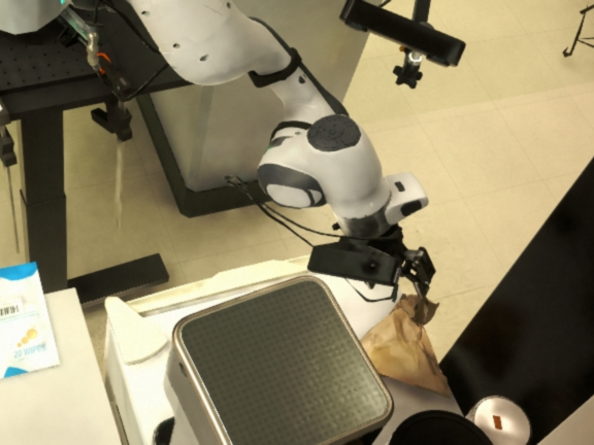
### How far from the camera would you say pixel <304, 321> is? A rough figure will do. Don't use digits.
Three feet

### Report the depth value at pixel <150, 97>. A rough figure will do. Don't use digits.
Nine feet

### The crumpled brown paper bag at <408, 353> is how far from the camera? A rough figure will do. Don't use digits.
Five feet

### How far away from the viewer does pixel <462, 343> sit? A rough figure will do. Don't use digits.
Five feet

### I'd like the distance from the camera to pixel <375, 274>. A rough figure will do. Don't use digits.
Four feet

